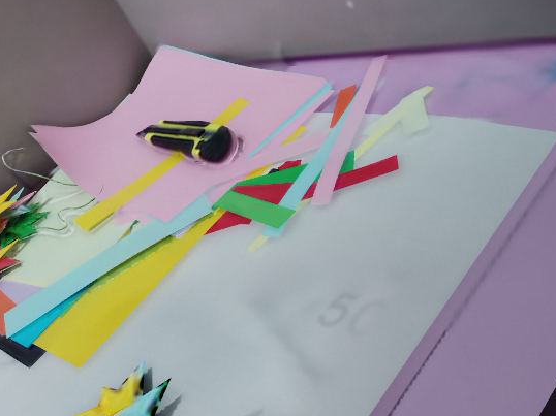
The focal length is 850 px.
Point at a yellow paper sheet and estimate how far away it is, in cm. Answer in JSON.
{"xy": [96, 313], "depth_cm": 70.3}
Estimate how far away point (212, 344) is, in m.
0.601
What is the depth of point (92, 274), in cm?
74.1
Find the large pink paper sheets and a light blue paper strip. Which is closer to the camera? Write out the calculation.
Large pink paper sheets: pixel (95, 157), depth ≈ 92.7 cm
Light blue paper strip: pixel (128, 247), depth ≈ 74.4 cm
Comparison: 74.4 < 92.7
Closer: light blue paper strip
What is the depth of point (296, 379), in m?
0.531
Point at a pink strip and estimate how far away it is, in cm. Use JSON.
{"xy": [334, 157], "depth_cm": 69.0}
